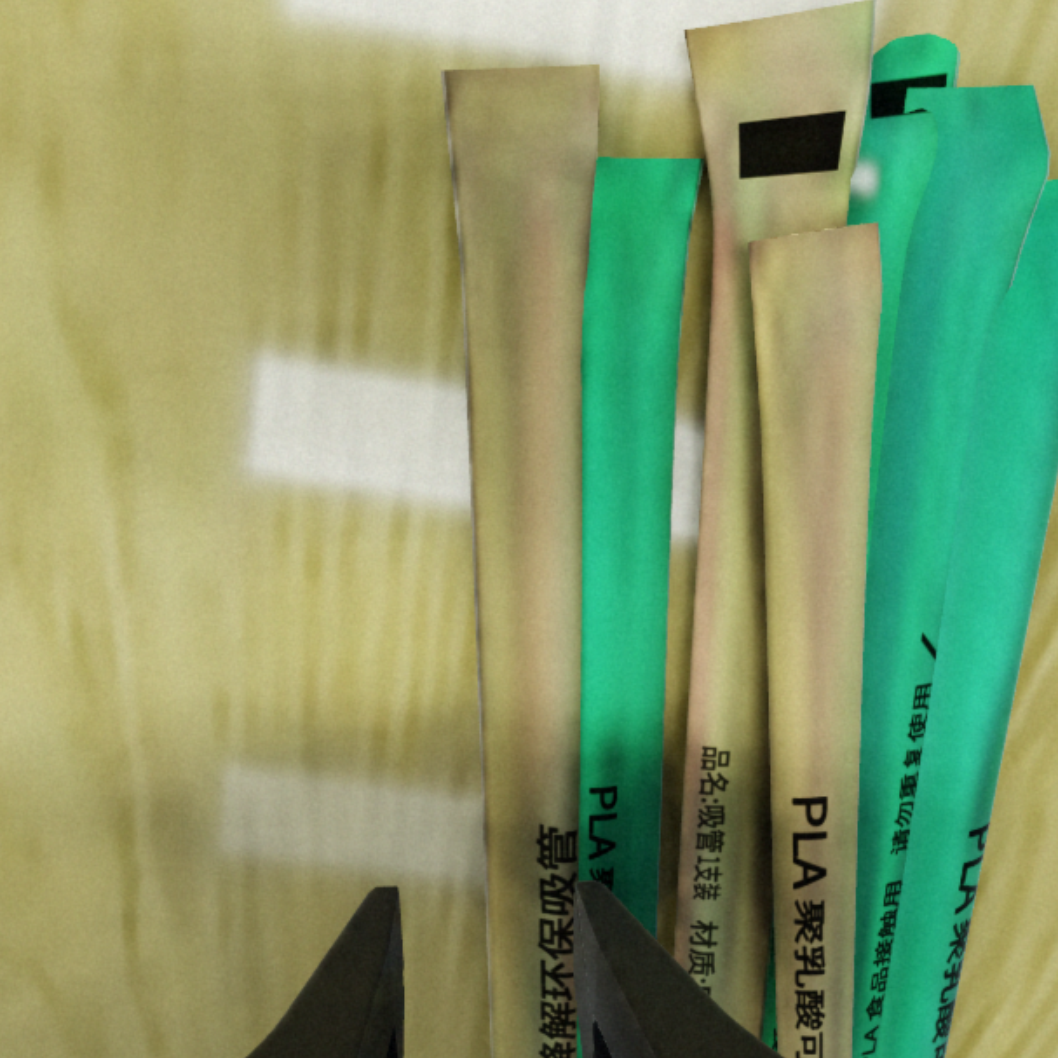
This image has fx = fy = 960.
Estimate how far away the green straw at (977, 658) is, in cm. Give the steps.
Real span: about 1.0 cm
Edges: (938, 651), (1019, 666)
Span in pixels = sqrt((1019 - 938)^2 + (666 - 651)^2) = 82 px
Distance from the camera = focal length * real span / span in pixels = 960 * 1.0 / 82 = 11.7 cm
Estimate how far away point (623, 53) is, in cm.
9.4
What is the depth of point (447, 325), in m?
0.104
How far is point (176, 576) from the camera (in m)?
0.115
